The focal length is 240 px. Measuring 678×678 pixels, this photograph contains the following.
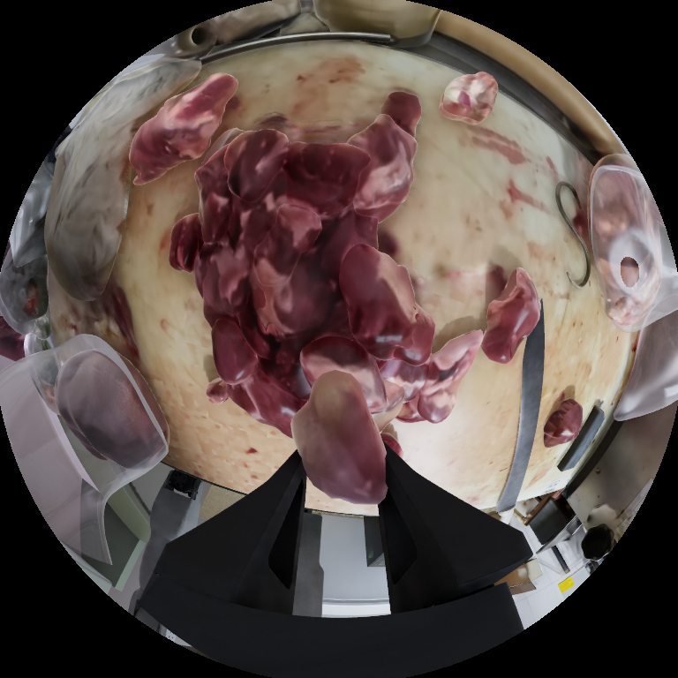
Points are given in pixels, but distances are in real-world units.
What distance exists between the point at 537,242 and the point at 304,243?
0.188 metres

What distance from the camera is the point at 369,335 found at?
127mm

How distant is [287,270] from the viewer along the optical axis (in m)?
0.120

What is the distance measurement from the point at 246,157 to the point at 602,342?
1.308 ft

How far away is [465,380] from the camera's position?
177mm

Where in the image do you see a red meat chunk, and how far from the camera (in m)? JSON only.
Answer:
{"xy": [168, 139], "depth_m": 0.091}

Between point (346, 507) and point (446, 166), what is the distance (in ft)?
1.134

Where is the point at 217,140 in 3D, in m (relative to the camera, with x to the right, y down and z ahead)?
(-0.089, -0.145, 0.115)

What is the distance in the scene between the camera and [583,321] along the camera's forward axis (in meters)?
0.158

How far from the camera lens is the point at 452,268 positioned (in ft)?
0.492

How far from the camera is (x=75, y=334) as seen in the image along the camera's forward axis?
0.555 ft

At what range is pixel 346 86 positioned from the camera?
0.345ft

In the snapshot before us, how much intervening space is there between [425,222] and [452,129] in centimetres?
8.7

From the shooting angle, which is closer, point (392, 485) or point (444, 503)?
point (444, 503)

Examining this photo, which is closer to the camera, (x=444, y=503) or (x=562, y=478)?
(x=444, y=503)

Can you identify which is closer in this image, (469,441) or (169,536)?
(469,441)

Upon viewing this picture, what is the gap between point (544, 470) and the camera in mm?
232

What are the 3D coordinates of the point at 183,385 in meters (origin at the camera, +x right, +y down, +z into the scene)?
(-0.143, 0.042, 0.183)

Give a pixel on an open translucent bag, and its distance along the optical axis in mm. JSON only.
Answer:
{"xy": [94, 444], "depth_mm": 94}
